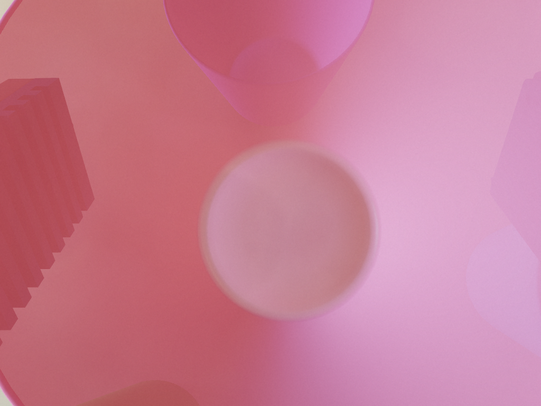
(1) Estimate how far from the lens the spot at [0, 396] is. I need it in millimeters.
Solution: 218 mm from the camera.
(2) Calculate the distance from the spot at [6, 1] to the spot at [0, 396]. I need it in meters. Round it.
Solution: 0.22 m
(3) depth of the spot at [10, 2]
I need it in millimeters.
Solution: Maybe 247 mm.
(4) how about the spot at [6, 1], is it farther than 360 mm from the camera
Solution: no
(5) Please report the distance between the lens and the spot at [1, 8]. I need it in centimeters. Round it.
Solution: I'd estimate 25 cm.
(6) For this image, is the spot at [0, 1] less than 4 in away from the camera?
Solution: no
